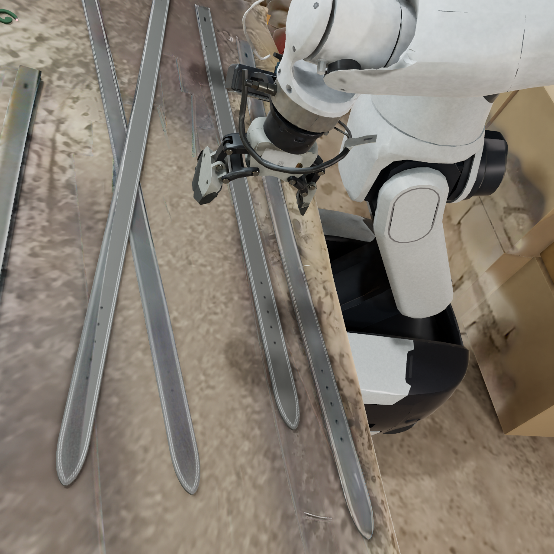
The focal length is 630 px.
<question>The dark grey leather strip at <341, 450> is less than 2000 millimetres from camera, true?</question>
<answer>Yes.</answer>
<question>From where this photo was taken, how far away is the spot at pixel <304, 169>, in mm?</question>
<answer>Roughly 615 millimetres.</answer>
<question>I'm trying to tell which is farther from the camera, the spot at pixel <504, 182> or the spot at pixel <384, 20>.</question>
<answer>The spot at pixel <504, 182>.</answer>
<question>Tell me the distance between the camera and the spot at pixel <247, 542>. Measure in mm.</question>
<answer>Roughly 713 millimetres.</answer>
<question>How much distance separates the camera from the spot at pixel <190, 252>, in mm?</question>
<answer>Roughly 936 millimetres.</answer>
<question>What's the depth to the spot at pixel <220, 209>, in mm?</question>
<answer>Roughly 1020 millimetres.</answer>
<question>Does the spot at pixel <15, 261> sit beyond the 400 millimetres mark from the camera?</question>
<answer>Yes.</answer>
